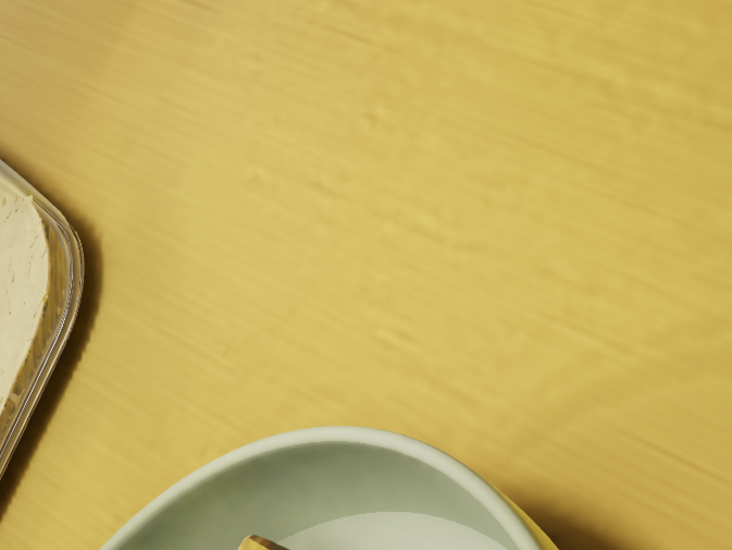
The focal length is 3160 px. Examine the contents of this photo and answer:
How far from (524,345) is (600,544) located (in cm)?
5.1

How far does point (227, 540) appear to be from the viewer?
61.7cm

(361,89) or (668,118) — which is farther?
(361,89)

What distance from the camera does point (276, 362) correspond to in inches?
25.98

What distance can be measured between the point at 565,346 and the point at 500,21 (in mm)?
83

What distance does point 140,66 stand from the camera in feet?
2.448

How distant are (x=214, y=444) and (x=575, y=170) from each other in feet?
0.364

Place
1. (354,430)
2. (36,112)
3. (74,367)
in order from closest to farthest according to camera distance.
(354,430)
(74,367)
(36,112)

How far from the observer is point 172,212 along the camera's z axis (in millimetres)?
713

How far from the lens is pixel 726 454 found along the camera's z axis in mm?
544

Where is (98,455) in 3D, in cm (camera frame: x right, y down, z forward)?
(-6.0, 4.0, 70.2)

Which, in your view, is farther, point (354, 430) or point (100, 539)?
point (100, 539)

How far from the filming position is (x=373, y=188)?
0.654 metres

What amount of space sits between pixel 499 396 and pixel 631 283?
0.037 metres

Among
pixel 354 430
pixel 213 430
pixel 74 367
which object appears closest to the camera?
pixel 354 430

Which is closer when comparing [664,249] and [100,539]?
[664,249]

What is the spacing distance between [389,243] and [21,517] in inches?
5.04

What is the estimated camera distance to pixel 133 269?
71.7cm

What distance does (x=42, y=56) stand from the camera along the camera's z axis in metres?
0.786

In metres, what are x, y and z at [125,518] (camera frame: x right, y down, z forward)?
(-0.052, 0.053, 0.684)

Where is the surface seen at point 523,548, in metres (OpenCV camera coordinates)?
(0.026, 0.045, 0.524)

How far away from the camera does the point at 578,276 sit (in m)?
0.592

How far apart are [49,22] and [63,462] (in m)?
0.131
